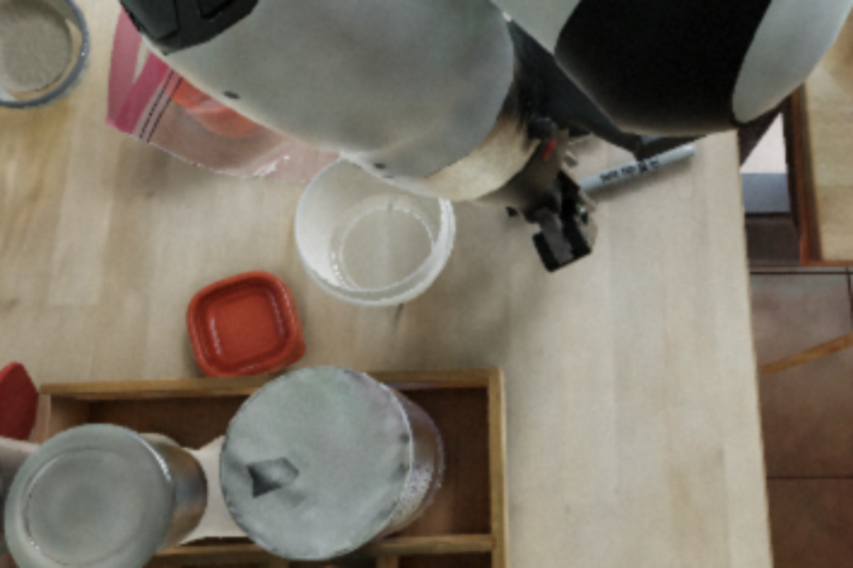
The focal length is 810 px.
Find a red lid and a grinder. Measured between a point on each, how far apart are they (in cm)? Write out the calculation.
Red lid: pixel (222, 340), depth ≈ 52.0 cm
Grinder: pixel (66, 494), depth ≈ 31.3 cm
Gap across the image ≈ 4.1 cm
Depth gap = 52.0 - 31.3 = 20.7 cm
Total distance = √(gap across the image² + depth gap²) = √(4.1² + 20.7²) = 21.1 cm
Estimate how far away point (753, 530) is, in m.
0.50
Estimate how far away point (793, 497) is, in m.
1.37
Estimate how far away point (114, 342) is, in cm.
52.3
